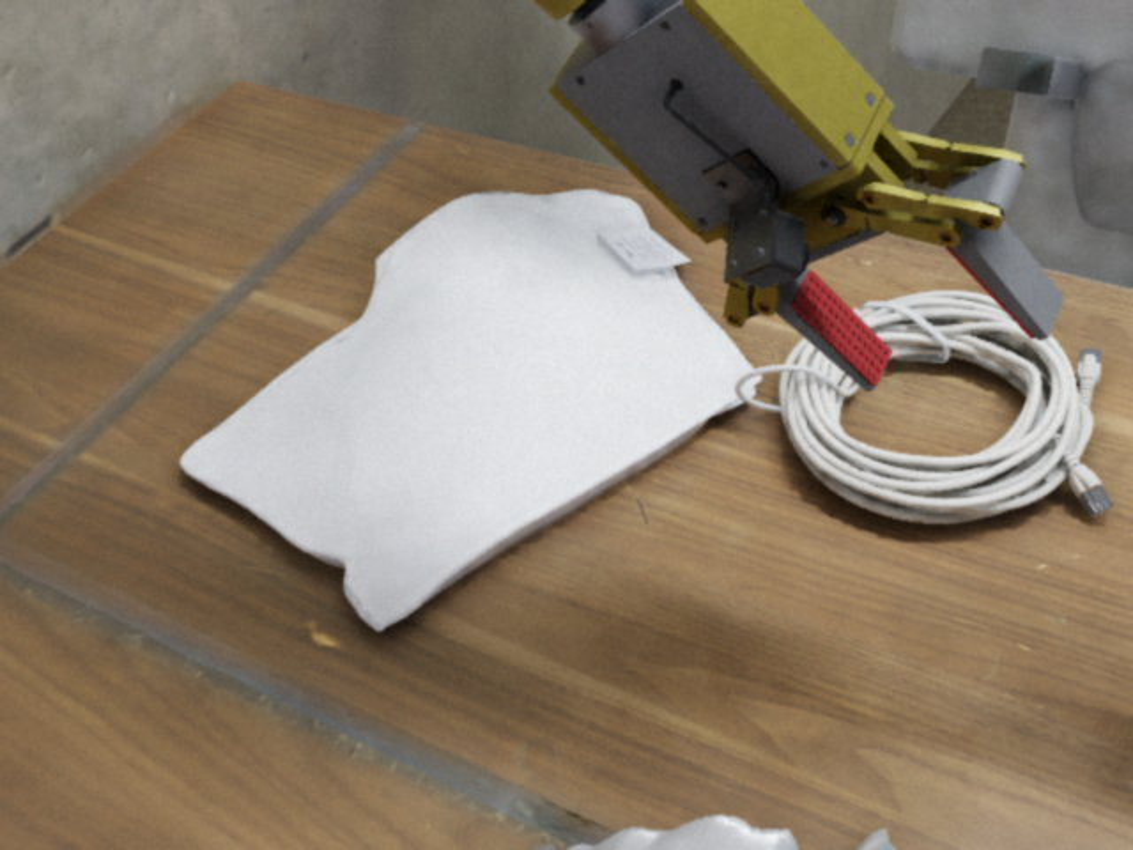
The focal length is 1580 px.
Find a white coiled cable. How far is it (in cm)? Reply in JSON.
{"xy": [921, 486], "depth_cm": 82.7}
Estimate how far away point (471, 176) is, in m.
1.175
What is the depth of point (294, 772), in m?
0.816
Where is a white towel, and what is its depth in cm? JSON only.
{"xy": [447, 409], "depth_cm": 93.0}
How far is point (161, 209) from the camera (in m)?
1.224
